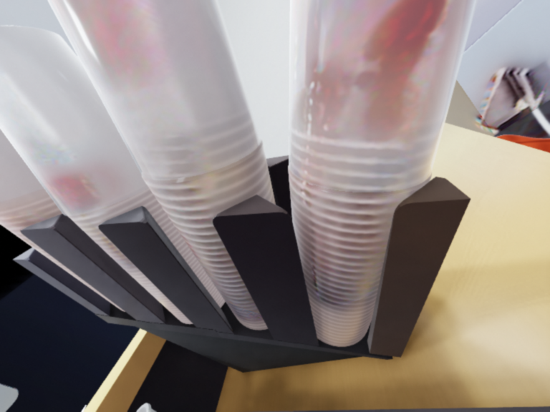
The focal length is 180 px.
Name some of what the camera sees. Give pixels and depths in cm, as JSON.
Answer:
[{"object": "black cup holder", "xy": [427, 234], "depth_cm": 10.0}]

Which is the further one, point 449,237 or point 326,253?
point 326,253

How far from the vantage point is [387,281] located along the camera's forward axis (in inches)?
5.07

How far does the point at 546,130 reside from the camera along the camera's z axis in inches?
19.80

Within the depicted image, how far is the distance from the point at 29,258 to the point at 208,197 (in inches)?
11.36

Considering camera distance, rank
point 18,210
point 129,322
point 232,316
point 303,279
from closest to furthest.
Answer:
point 303,279
point 18,210
point 232,316
point 129,322

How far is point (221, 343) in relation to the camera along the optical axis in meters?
0.29

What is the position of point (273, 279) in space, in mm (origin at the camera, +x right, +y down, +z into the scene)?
(-1, 61, 152)

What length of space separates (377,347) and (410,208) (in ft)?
0.60

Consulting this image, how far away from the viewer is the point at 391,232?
104 millimetres

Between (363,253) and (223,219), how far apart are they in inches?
3.77

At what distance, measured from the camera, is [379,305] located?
0.15 metres

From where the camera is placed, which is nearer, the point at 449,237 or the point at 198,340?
the point at 449,237

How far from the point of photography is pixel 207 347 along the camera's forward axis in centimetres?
32.0

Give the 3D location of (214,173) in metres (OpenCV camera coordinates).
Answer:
(-0.037, -0.020, 0.112)

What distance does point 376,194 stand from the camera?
3.80 inches

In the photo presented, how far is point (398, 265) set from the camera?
0.12m

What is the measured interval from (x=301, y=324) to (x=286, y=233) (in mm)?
131
